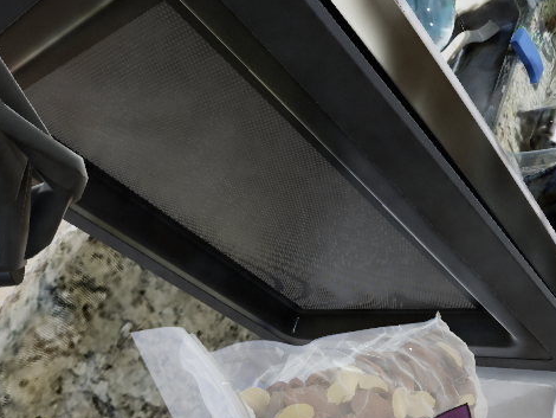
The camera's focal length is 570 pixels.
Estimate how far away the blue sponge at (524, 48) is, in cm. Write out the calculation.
Physical size ≈ 10.7 cm
Opposite edges: (515, 31), (539, 77)
Size in pixels = √((539 − 515)² + (77 − 31)²) = 52 px
Depth = focal length × physical size ÷ size in pixels = 570 × 10.7 ÷ 52 = 117.3 cm
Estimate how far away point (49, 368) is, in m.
0.384
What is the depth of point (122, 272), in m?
0.431
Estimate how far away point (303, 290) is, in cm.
40.4
